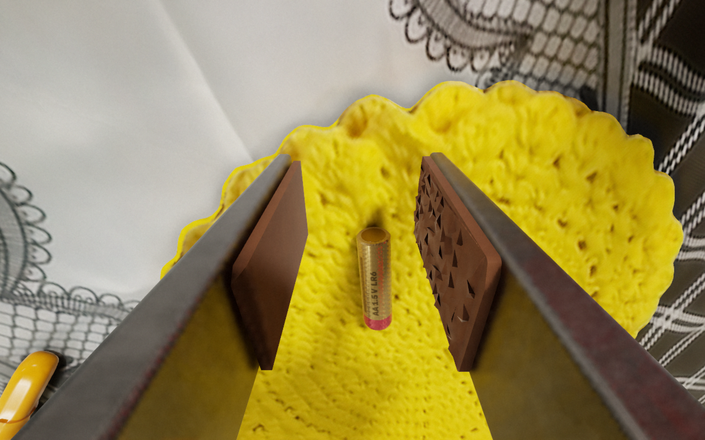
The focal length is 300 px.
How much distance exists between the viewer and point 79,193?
0.112 metres

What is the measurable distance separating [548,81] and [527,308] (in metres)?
0.122

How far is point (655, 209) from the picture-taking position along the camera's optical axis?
0.473 ft

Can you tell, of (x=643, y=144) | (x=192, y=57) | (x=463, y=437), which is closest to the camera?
(x=192, y=57)

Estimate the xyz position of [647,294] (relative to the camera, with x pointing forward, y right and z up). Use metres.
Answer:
(0.173, 0.173, -0.044)

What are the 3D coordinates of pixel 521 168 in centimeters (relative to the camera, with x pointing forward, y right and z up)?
(12.4, 7.1, 2.2)

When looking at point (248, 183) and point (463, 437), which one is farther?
point (463, 437)

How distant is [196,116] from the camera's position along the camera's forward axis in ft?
0.346

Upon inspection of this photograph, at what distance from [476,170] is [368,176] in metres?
0.046

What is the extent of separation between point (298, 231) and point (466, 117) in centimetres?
7.6

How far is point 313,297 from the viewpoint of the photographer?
0.455 ft

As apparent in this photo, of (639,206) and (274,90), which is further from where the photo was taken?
(639,206)

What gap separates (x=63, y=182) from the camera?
109mm

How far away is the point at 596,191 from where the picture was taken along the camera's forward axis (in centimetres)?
13.6

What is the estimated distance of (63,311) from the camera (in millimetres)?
134

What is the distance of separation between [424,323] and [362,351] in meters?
0.038

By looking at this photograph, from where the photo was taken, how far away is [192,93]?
10.2cm
